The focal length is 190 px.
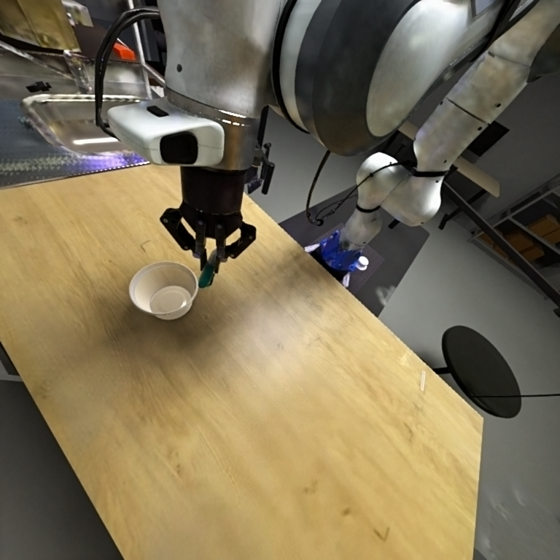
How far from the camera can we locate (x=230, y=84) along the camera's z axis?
0.153 metres

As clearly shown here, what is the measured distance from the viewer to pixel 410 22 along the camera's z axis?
0.347 feet

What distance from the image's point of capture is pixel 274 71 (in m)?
0.165

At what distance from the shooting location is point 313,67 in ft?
0.410

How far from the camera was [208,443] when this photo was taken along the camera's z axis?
330mm

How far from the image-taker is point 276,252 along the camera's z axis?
0.598 metres

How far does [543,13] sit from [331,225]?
786 millimetres

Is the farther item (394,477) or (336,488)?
(394,477)

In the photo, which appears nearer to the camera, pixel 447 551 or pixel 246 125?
pixel 246 125

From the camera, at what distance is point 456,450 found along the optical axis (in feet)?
1.491

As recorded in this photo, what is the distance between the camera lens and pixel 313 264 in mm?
620

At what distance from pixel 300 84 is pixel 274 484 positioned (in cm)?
53.8

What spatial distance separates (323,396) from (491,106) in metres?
0.670

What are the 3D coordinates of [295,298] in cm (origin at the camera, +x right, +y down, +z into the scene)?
(4.4, 5.2, 53.4)

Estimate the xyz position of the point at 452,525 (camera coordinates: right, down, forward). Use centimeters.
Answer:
(34.3, 48.8, 37.7)

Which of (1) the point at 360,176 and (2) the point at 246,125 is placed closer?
(2) the point at 246,125

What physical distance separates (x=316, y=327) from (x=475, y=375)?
4.384ft

